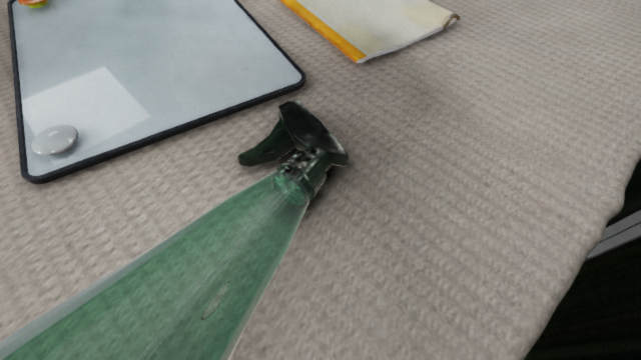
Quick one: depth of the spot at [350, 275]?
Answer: 178 millimeters.
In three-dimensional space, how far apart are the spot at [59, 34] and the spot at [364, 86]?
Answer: 317 millimeters.
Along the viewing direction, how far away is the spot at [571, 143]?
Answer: 244 millimeters.
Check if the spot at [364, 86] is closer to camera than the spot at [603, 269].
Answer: Yes.
